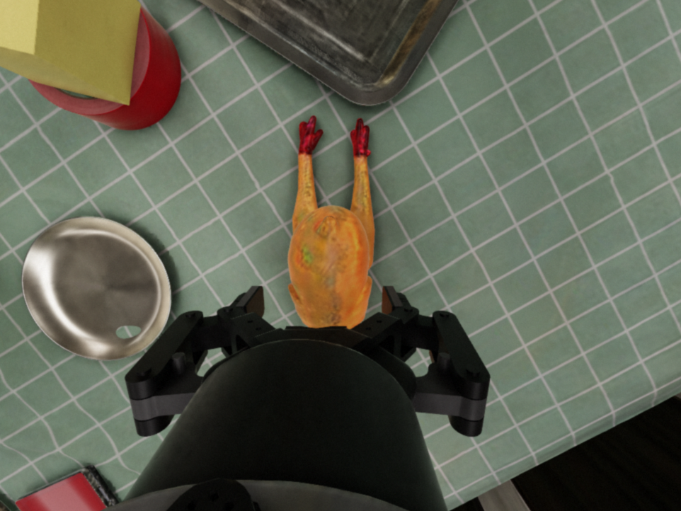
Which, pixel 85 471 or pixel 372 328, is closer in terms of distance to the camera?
pixel 372 328

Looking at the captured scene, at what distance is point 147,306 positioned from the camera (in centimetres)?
28.3

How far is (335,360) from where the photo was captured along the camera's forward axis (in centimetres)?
7.6

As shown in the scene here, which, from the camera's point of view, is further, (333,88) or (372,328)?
(333,88)

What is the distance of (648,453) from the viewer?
0.492 meters

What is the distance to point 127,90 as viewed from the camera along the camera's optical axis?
213 millimetres

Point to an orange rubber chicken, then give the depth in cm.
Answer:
(339, 242), 20.8 cm

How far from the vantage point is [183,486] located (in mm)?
38

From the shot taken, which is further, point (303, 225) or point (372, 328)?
point (303, 225)

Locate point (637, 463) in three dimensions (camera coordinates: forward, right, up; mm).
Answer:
(476, 493, -345)

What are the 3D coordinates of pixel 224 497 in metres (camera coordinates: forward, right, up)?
(0.026, -0.011, -0.022)

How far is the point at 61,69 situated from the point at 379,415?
24.4cm

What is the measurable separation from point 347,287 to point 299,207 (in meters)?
0.085

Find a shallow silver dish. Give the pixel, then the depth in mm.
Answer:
(75, 271), 278 mm

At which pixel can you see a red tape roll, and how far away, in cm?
[155, 73], 22.3 cm

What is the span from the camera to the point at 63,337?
0.279 m

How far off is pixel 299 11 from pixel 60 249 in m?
0.310

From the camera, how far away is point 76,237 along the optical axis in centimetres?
27.1

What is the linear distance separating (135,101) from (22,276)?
0.200 m

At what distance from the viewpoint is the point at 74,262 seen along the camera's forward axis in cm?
27.7
